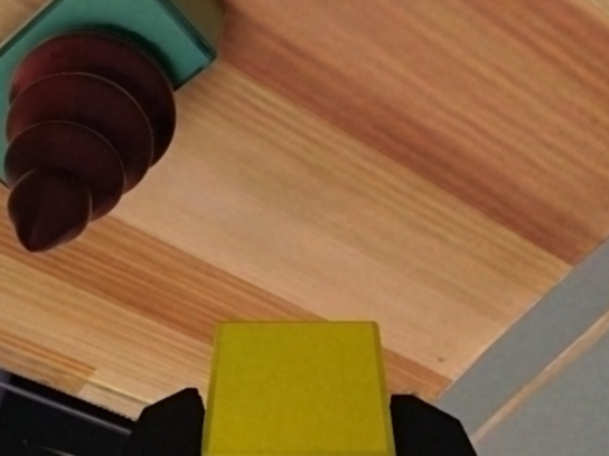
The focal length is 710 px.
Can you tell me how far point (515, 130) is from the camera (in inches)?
7.56

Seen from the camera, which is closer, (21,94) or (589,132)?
(21,94)

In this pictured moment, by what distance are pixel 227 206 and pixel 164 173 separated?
2.0 centimetres

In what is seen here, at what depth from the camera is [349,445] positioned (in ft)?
0.361

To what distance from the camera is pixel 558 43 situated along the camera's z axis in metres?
0.177

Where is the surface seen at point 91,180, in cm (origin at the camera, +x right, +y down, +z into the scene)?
(-3.6, -0.8, 11.9)

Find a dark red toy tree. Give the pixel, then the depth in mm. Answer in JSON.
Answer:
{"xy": [106, 103], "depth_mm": 126}

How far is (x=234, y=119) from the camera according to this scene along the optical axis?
7.38 inches

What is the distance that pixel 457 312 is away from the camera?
23.2cm

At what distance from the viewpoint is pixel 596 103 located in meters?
0.188

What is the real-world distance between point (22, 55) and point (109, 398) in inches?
5.70

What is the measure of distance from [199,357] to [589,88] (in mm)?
146

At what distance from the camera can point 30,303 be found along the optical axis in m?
0.225

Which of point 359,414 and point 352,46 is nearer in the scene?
point 359,414

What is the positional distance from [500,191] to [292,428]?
0.116 metres

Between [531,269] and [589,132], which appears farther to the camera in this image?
[531,269]

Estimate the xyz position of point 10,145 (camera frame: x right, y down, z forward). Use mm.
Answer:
(-50, -14, 120)

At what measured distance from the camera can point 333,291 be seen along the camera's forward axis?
0.225m
